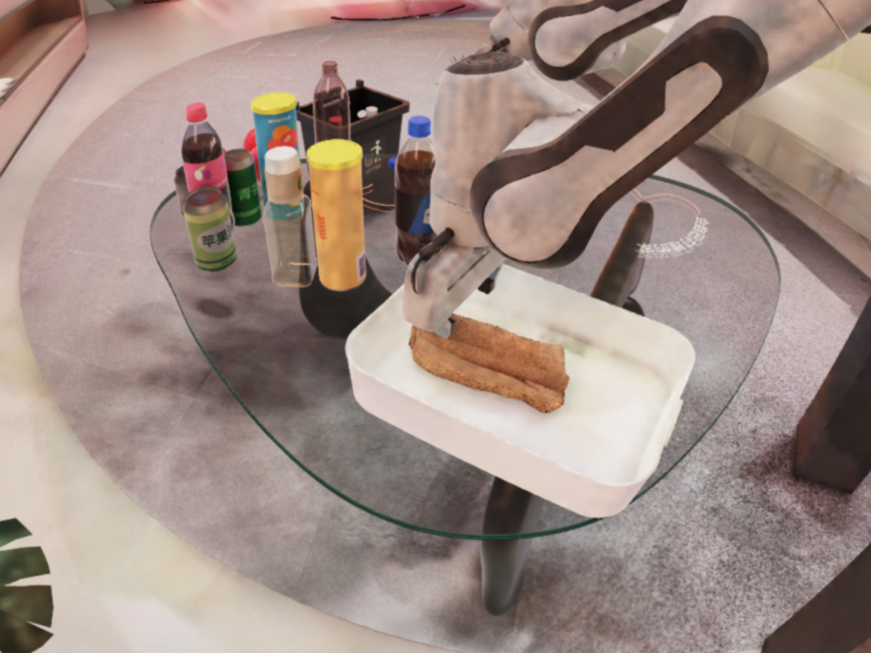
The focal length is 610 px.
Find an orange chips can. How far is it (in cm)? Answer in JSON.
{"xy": [330, 232], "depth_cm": 78.3}
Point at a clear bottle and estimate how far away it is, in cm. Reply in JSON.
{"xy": [287, 250], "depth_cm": 79.8}
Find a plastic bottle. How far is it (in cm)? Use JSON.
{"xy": [326, 106], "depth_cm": 98.5}
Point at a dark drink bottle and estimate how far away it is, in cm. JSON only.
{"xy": [199, 143], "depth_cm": 80.0}
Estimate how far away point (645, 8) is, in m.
0.696
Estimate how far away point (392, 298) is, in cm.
72.3
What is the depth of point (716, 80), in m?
0.363
